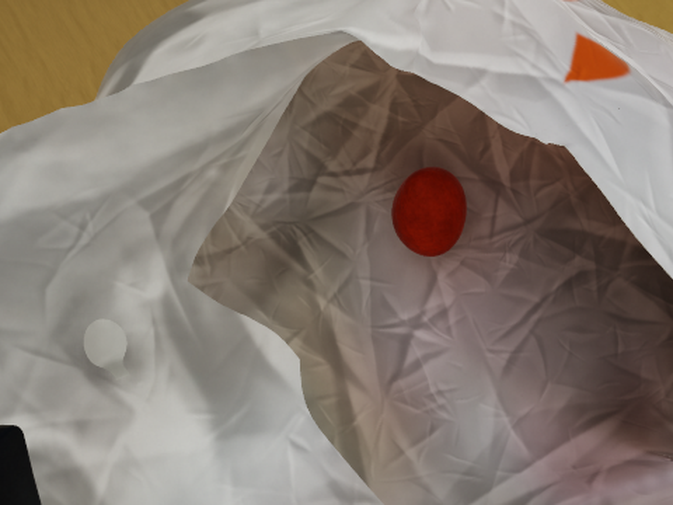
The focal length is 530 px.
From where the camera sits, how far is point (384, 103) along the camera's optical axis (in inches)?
13.20

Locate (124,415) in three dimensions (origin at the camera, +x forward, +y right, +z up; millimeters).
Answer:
(154, -59, -46)

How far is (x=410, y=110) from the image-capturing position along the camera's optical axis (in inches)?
13.20

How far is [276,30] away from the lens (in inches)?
5.67

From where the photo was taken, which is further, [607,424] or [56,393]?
[607,424]

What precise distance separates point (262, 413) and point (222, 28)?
0.368ft

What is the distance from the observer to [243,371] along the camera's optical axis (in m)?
0.170

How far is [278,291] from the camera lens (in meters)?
0.292

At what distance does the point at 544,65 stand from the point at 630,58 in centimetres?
5.9

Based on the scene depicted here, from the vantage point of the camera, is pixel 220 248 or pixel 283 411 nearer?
pixel 283 411

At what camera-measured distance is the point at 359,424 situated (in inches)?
10.93

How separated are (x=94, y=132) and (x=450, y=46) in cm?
9.6

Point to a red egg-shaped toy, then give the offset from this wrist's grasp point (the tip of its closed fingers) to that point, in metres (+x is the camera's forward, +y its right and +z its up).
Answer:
(424, 222), offset (0.193, 0.042, 0.043)

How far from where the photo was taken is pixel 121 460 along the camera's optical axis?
14.9 cm

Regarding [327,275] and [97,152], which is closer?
[97,152]

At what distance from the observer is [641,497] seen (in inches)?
9.28

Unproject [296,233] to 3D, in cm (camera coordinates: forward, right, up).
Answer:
(30.2, -2.2, 1.1)

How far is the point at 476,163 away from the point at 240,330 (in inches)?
7.99
